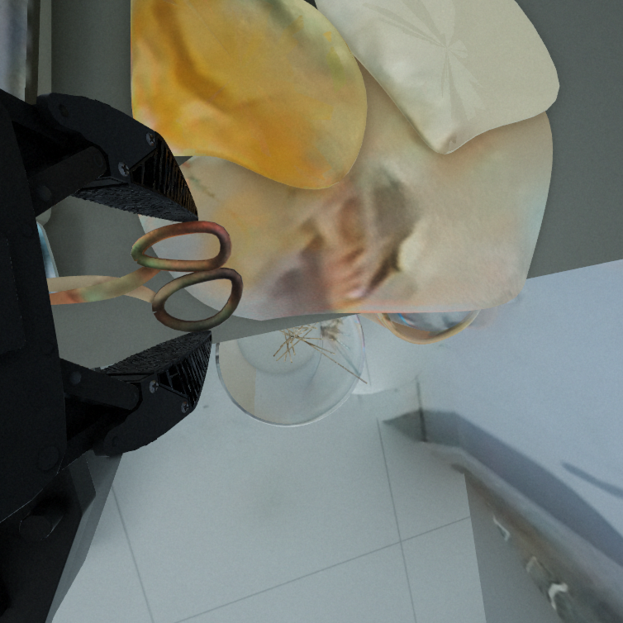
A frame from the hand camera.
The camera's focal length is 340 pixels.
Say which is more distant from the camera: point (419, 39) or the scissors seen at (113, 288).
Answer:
Point (419, 39)
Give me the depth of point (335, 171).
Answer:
0.259 m
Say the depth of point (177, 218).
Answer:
0.179 m
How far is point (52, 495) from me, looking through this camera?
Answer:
0.665 m
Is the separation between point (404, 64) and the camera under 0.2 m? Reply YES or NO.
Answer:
NO
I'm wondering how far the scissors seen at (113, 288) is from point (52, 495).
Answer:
0.722 m
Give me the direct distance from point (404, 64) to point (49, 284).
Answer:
0.278 m
